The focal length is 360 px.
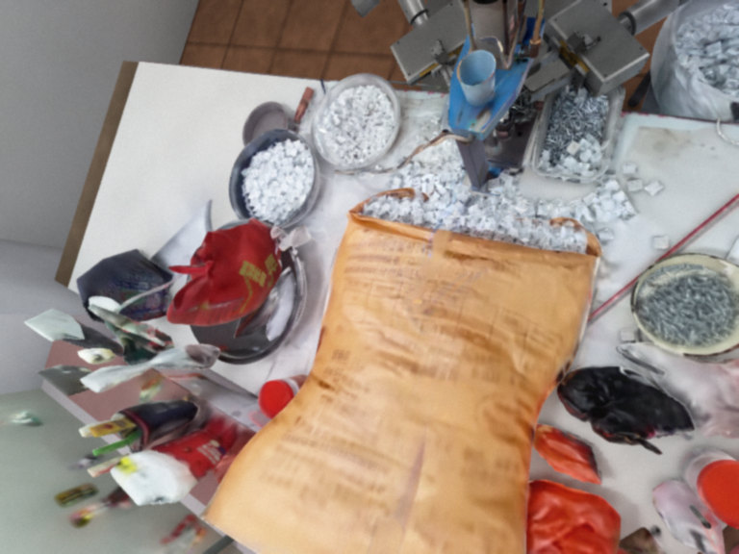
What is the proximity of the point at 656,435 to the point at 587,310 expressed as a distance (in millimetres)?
224

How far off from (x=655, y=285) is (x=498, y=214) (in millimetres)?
309

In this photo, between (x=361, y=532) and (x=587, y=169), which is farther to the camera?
(x=587, y=169)

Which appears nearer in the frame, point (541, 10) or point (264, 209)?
point (541, 10)

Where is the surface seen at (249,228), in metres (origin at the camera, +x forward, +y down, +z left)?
(0.828, -0.111, 0.273)

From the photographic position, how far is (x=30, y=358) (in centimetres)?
105.8

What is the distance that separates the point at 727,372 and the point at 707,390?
0.041 metres

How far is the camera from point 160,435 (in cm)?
77.4

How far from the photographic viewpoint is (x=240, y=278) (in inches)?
31.11

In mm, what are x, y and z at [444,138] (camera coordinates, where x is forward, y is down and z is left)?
(546, -207, -112)

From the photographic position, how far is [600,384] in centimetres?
66.8

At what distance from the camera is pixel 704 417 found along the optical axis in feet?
1.934

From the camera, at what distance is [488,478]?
60.2cm

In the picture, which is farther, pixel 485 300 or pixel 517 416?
pixel 485 300

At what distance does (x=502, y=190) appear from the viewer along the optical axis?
0.798 m

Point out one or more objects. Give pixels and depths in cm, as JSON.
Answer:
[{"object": "red bag", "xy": [237, 259], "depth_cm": 79.2}, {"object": "red pack", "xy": [169, 484], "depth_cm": 64.2}]

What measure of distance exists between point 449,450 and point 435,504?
8.5 centimetres

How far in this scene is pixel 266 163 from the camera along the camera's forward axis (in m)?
1.002
